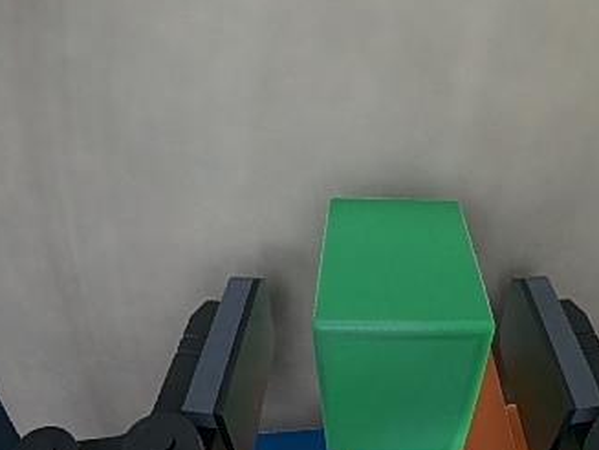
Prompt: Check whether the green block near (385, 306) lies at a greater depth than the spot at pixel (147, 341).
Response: No

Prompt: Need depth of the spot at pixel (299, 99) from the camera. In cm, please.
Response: That's 9.6 cm.

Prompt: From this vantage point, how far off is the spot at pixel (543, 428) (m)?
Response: It's 0.075 m away.

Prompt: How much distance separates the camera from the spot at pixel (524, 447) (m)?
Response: The camera is 0.100 m from the spot at pixel (524, 447).

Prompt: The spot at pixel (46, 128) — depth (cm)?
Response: Estimated at 10.7 cm.

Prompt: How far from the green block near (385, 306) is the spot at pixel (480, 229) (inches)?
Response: That's roughly 1.7 in.

